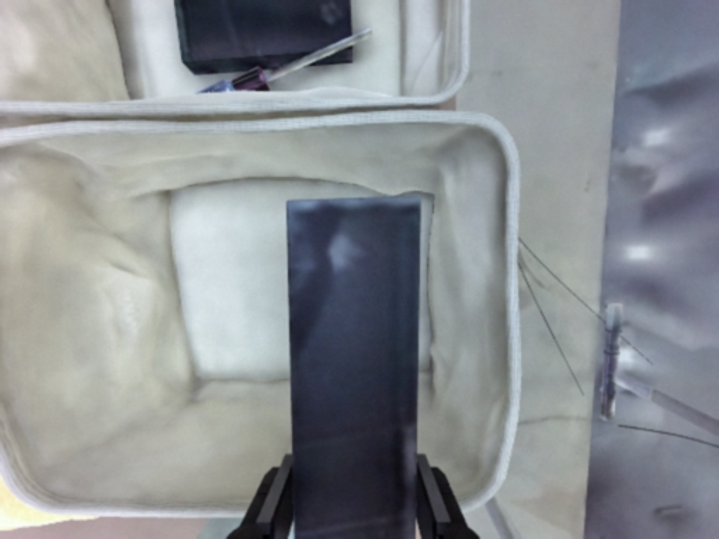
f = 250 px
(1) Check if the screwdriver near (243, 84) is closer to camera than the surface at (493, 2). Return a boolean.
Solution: True
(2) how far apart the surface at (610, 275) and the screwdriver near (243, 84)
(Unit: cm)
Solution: 168.5
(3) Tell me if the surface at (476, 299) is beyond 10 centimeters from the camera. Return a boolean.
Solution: True
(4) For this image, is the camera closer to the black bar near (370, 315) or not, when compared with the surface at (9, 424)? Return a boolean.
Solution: True
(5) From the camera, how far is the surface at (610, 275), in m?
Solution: 1.220
